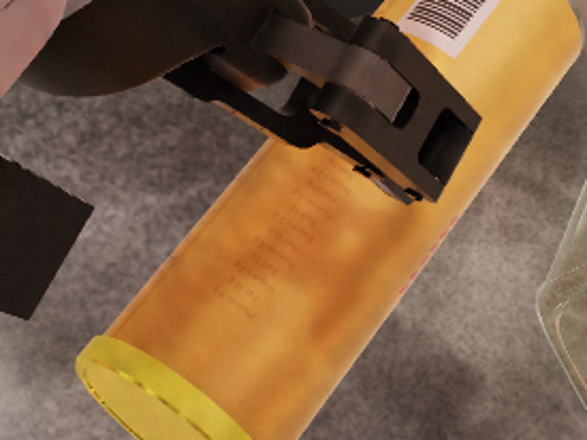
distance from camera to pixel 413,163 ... 0.32m
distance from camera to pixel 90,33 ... 0.27m
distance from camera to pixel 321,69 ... 0.30m
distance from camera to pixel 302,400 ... 0.42m
